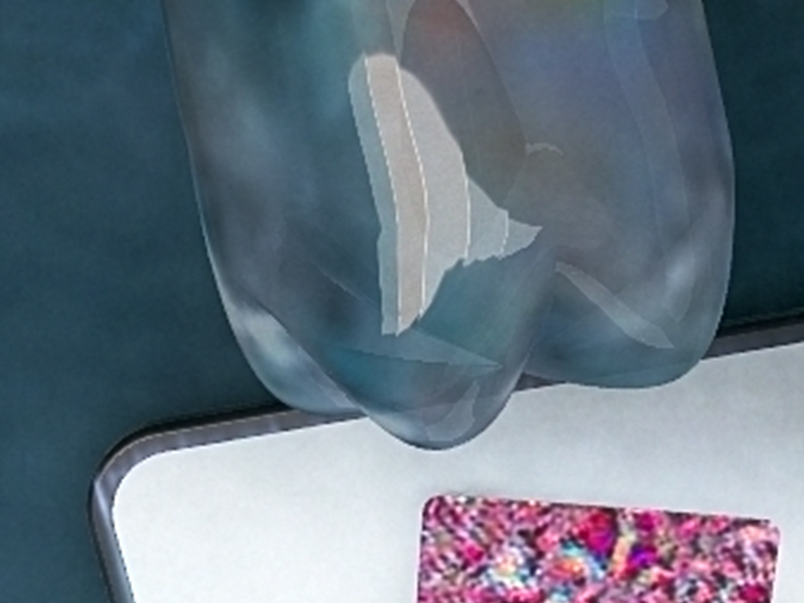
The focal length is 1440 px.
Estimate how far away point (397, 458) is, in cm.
22.2
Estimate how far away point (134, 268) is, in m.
0.217
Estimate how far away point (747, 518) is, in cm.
22.6
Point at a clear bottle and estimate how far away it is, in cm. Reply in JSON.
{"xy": [382, 29], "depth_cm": 14.6}
